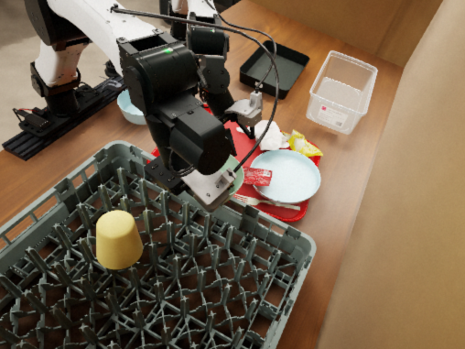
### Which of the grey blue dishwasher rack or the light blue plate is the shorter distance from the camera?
grey blue dishwasher rack

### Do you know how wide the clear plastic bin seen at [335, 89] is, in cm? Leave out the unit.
18.4

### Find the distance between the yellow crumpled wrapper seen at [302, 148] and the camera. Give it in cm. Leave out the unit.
91.9

